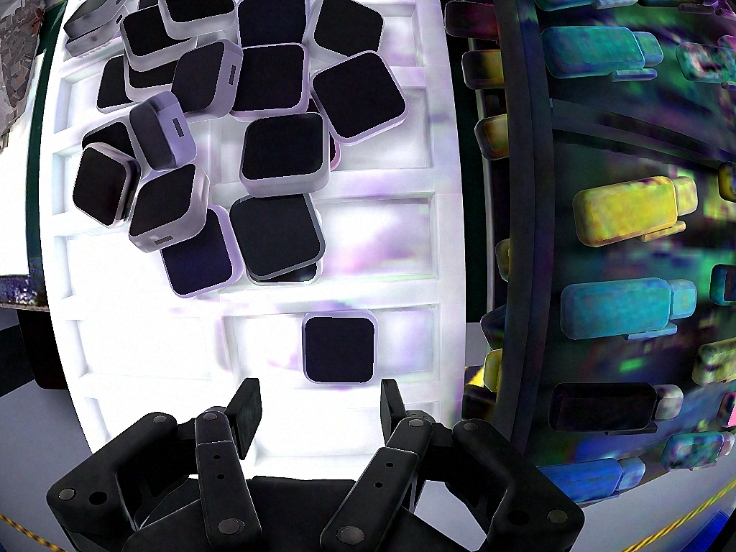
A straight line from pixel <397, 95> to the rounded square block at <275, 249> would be 10.9 centimeters long.
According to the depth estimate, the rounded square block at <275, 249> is 18.5 centimeters from the camera.
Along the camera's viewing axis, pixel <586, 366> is 16.7 centimeters out.
